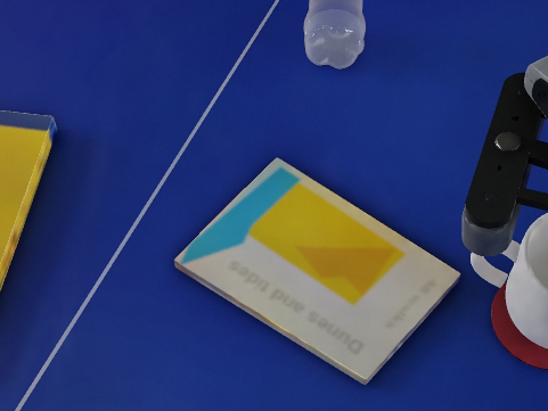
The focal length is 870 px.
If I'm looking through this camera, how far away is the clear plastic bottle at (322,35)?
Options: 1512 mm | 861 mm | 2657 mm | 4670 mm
861 mm
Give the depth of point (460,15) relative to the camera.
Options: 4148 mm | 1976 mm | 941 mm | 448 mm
941 mm
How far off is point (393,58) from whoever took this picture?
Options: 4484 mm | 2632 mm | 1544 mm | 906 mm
906 mm
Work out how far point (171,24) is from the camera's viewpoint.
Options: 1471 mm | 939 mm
939 mm
